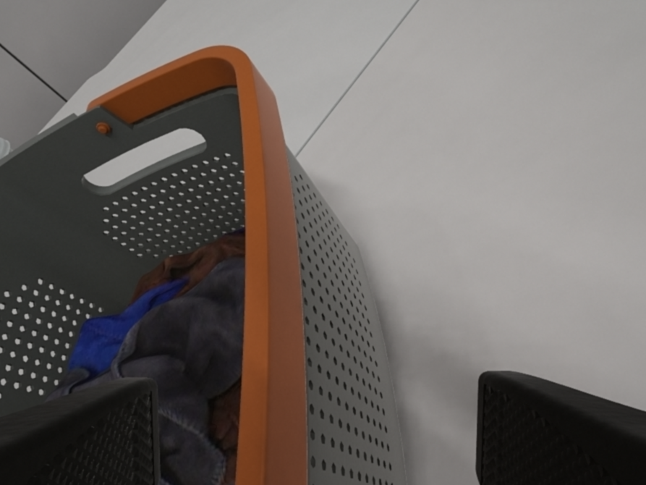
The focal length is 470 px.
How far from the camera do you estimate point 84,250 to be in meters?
0.41

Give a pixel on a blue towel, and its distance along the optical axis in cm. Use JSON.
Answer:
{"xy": [95, 335], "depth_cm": 34.7}

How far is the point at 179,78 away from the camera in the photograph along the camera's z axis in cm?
29.5

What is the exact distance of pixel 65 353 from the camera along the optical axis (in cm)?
37.9

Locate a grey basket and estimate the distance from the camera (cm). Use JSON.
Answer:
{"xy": [41, 213], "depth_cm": 37.1}

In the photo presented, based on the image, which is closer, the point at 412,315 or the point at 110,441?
the point at 110,441

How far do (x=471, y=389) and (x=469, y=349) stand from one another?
0.03m

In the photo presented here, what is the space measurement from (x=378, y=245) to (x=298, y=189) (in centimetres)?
13.4

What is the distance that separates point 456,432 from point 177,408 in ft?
0.57

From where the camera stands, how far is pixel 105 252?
1.370 ft

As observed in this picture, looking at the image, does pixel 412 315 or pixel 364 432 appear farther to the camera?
pixel 412 315

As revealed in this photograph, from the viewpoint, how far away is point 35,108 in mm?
897

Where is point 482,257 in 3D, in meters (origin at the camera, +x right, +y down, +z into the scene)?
(0.119, 0.011, 0.348)

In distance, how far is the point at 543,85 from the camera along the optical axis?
0.40m

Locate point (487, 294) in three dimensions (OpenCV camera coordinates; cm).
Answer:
(11.7, 3.7, 33.2)

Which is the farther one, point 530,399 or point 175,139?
point 175,139

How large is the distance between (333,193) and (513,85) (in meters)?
0.19

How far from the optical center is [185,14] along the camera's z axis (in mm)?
827

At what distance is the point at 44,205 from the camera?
36.8cm
